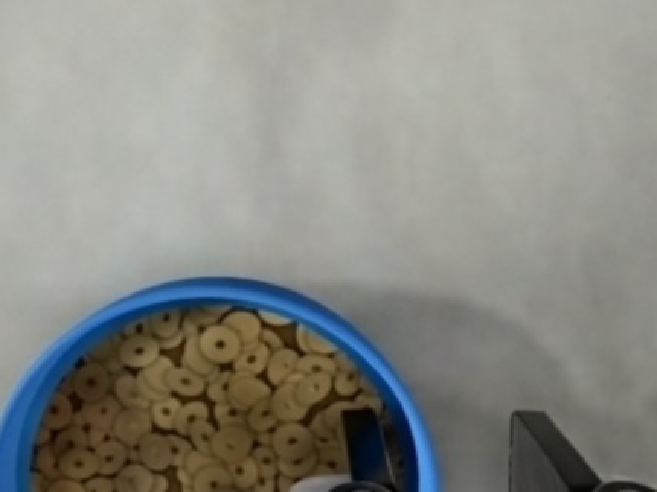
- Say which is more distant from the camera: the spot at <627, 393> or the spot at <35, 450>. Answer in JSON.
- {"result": "spot at <627, 393>"}
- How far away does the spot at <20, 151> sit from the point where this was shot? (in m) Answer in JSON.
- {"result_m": 0.184}
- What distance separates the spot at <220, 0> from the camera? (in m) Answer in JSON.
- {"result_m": 0.181}
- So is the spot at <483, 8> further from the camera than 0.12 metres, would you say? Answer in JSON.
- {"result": true}
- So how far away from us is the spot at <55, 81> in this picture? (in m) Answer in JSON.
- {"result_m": 0.181}
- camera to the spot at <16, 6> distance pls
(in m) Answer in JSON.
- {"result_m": 0.178}
